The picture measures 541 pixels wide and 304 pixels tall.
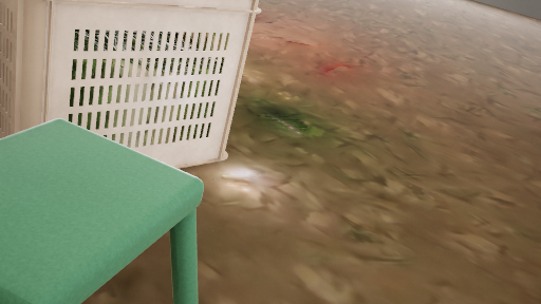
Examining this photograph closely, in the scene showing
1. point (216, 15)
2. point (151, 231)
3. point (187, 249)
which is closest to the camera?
point (151, 231)

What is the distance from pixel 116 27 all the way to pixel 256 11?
0.288 metres

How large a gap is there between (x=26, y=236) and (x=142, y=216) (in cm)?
10.5

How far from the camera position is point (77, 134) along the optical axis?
62.3 cm

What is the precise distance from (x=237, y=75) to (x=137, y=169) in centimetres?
51.7

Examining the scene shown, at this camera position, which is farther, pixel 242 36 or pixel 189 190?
pixel 242 36

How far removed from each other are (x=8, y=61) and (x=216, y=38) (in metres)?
0.358

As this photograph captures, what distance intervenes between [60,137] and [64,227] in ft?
0.571

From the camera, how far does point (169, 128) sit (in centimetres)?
104.4

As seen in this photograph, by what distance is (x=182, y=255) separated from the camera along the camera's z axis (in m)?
0.626

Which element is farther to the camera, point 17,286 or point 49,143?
point 49,143

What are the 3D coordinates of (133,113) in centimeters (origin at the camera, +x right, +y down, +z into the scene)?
(-25.5, -7.2, 97.1)

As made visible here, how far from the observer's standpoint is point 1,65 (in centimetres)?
87.5

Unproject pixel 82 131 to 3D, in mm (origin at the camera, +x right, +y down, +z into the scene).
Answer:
(-228, -25, 633)

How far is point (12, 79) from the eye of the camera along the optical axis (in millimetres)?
845

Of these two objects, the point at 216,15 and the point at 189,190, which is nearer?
the point at 189,190

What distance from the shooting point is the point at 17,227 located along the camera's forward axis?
1.483 feet

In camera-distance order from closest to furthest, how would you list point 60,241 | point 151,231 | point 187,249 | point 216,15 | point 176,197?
point 60,241 → point 151,231 → point 176,197 → point 187,249 → point 216,15

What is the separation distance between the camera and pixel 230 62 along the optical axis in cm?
104.2

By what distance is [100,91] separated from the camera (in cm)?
90.2

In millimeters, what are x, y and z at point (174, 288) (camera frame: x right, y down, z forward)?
(-121, 173, 658)

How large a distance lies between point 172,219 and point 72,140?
0.163m

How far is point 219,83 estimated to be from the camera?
1.051 m
